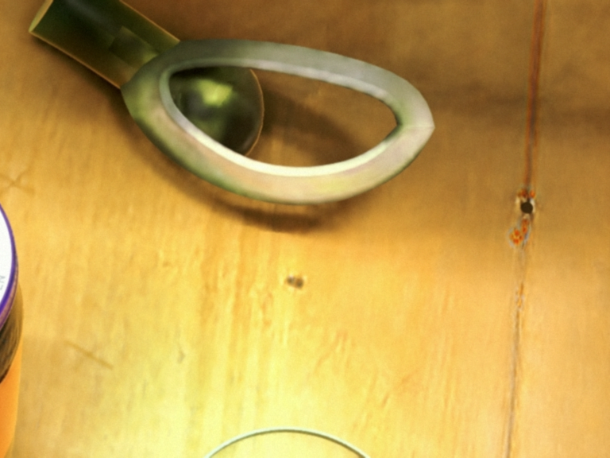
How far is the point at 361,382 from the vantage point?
0.721 metres

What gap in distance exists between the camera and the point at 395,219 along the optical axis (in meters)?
0.750

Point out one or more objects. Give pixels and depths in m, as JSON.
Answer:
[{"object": "elastic band", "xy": [349, 447], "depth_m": 0.707}]

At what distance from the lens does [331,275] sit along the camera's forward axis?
29.01 inches

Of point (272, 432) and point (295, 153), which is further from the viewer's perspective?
point (295, 153)

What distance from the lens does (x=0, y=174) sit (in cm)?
73.6

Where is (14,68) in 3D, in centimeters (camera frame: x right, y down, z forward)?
(-10.0, -5.5, 75.5)

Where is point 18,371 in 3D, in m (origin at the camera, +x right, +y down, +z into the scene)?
(-0.082, 0.041, 0.626)

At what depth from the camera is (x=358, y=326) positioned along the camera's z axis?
2.394ft

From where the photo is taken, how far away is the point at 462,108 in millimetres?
774

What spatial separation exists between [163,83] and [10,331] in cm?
15.4

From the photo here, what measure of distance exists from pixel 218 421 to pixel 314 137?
0.368 ft

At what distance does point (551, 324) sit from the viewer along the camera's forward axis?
74.1 centimetres

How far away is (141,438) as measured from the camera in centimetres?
70.1

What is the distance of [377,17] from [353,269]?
0.102 m

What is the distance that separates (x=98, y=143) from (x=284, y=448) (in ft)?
0.411

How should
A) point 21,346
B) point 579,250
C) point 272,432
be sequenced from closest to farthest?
1. point 21,346
2. point 272,432
3. point 579,250

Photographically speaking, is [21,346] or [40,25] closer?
[21,346]
